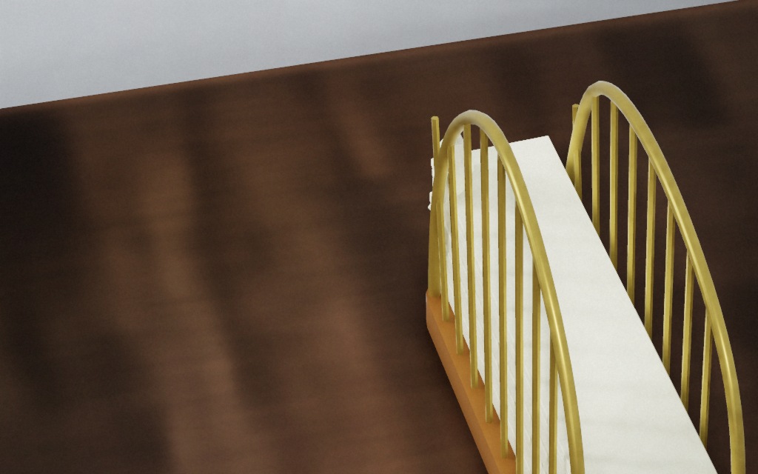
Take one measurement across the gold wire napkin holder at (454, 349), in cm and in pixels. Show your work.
Actual size ≈ 9.3 cm
Opposite edges: (453, 120), (523, 460)
Size in pixels = √((523 - 453)² + (460 - 120)²) = 347 px
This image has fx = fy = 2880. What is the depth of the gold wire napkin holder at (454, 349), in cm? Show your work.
Depth = focal length × actual size / size in pixels = 2880 × 9.3 / 347 = 77.2 cm
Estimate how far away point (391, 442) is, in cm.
81.6
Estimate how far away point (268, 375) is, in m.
0.84
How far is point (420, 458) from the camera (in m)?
0.81
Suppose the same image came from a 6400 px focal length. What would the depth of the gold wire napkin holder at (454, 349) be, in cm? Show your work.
Depth = focal length × actual size / size in pixels = 6400 × 9.3 / 347 = 171.5 cm
